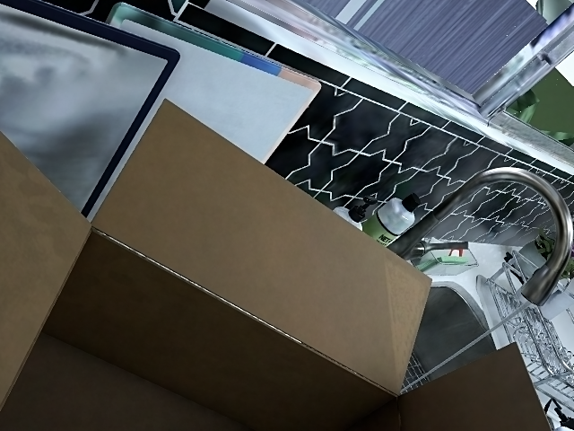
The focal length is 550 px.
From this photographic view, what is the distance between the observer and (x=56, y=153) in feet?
1.970

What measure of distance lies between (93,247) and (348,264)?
290mm

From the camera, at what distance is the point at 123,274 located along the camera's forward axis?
543 millimetres

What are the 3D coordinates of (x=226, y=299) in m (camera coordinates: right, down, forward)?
(-0.062, 0.086, 0.564)

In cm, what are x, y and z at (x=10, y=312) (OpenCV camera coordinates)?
(-19.9, 6.9, 39.5)

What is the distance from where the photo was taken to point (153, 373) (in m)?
0.635

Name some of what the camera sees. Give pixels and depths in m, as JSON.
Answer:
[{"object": "faucet spout", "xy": [540, 293], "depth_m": 0.958}, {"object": "silver dish rack", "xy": [545, 365], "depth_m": 1.218}]

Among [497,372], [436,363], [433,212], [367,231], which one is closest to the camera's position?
[497,372]

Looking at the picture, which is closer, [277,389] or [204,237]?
[204,237]

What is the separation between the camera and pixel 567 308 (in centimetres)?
154.1

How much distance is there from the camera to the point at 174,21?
57.2cm

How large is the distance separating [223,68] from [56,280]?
31.5 cm

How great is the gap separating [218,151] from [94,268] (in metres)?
0.175

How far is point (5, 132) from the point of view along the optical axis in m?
0.550

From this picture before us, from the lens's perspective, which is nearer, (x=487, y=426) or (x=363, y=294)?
(x=487, y=426)

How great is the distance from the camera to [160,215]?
54.5cm

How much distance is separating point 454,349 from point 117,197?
115.8 centimetres

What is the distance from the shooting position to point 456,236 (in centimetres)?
157.7
